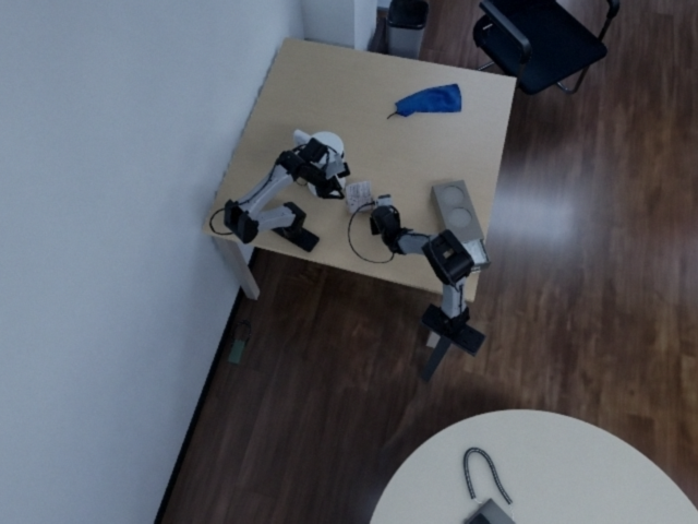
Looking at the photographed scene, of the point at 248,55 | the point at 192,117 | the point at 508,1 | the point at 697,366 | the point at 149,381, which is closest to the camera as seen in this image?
the point at 192,117

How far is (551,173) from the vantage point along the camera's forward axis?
9.526ft

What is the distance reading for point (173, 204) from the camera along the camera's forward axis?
67.43 inches

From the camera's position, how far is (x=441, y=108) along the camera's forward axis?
2.148 meters

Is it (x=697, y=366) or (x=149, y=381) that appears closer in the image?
(x=149, y=381)

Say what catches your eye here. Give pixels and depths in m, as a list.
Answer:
- black bent tube [509, 502]: 1.545 m
- blue cloth [441, 99]: 2.158 m
- grey box [458, 212]: 1.878 m

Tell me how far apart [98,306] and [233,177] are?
2.654 feet

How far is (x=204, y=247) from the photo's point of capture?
6.702 ft

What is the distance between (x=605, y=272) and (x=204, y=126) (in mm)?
2031

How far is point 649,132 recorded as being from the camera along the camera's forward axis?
3.000 metres

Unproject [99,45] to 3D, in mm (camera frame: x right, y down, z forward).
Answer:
(-576, -500, 1183)

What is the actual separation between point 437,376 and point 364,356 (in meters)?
0.348

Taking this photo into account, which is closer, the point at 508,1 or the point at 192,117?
the point at 192,117

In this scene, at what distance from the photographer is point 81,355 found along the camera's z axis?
1.379m

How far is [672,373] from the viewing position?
8.031 ft

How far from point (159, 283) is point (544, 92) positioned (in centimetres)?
250.2

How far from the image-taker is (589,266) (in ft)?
8.764

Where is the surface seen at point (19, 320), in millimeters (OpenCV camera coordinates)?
(-726, 128, 1118)
